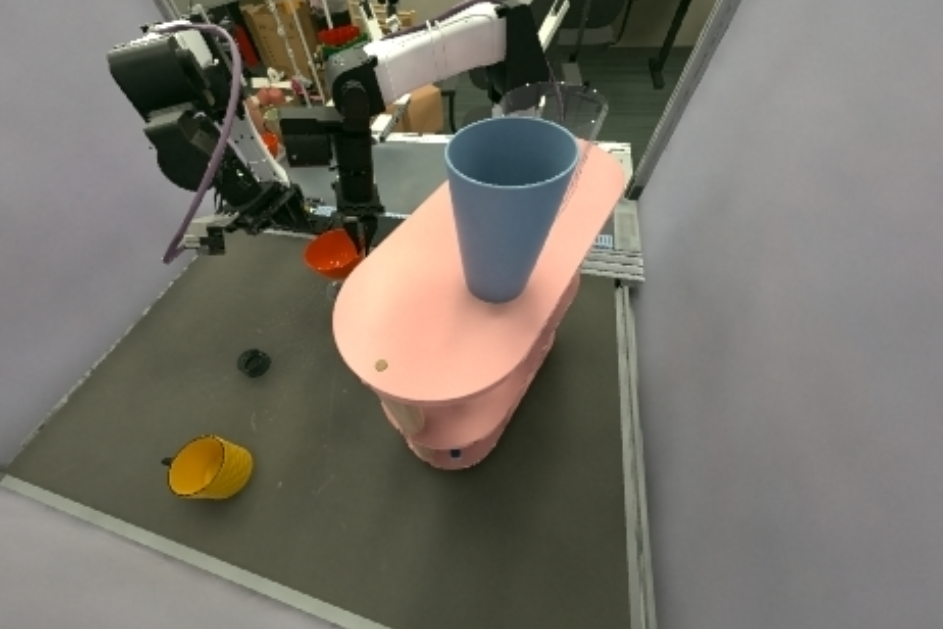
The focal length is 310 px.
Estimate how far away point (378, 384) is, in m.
0.238
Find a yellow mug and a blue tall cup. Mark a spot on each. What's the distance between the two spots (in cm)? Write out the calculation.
Yellow mug: at (192, 466), depth ~ 53.0 cm
Blue tall cup: at (497, 209), depth ~ 17.8 cm
Gap across the image ~ 54.4 cm
Depth gap = 53.0 - 17.8 = 35.2 cm
Total distance = sqrt(gap across the image**2 + depth gap**2) = sqrt(54.4**2 + 35.2**2) = 64.8 cm
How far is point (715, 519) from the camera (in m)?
0.379
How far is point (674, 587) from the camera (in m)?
0.428
